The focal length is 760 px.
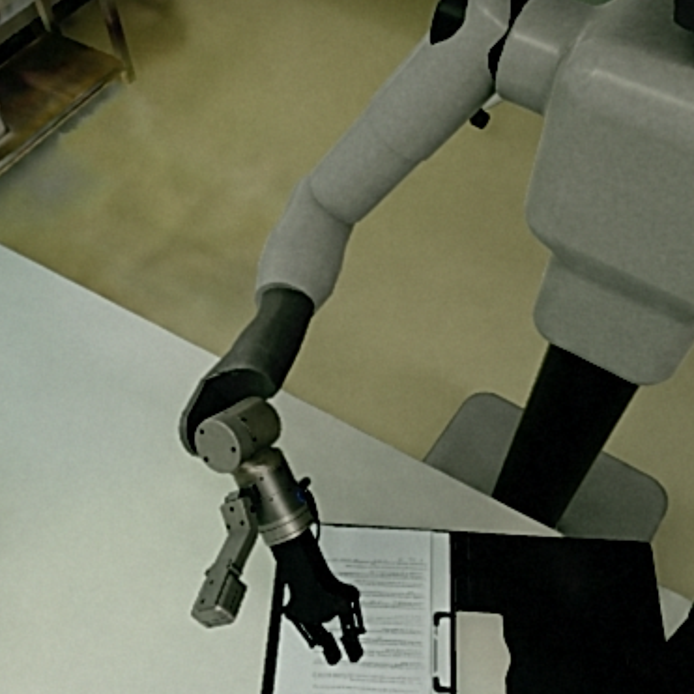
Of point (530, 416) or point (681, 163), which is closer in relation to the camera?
point (681, 163)

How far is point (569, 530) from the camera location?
1.509 m

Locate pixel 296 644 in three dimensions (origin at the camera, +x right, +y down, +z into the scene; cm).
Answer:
(-6.2, 36.6, 91.0)

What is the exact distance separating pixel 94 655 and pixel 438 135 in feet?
2.413

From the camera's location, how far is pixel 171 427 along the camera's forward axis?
43.78 inches

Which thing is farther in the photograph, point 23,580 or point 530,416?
point 530,416

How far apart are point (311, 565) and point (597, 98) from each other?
19.71 inches

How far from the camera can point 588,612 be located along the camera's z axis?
3.112 ft

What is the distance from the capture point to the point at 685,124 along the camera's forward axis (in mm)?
618

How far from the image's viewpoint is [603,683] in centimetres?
89.8

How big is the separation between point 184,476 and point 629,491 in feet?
3.148

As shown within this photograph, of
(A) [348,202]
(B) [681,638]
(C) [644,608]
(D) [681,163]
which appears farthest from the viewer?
(C) [644,608]

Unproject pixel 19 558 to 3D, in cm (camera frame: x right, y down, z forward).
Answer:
(-43.6, 28.2, 99.4)

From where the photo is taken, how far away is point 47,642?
929 millimetres

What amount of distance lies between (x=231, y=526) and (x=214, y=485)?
0.332m

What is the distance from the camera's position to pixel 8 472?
106.9cm

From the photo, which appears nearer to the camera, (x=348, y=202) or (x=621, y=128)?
(x=621, y=128)

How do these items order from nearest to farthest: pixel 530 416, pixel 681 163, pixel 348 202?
pixel 681 163 < pixel 348 202 < pixel 530 416

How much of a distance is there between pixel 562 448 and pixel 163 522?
22.34 inches

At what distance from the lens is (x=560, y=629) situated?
93.6 cm

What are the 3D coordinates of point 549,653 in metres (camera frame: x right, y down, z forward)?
(0.251, 0.380, 0.919)

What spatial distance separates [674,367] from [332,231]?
415mm

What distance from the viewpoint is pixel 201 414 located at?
78.5 centimetres
